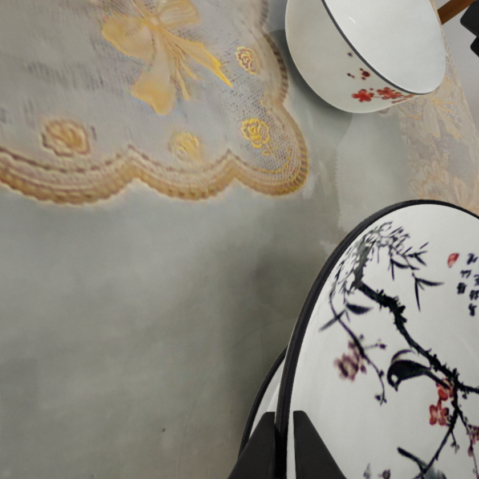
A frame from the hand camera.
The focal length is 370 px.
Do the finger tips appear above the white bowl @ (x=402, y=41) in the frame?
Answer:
No.
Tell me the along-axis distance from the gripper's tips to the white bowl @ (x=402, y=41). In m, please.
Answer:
0.268 m ahead.
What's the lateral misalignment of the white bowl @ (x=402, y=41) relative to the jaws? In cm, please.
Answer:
Something like 10.2 cm to the right.
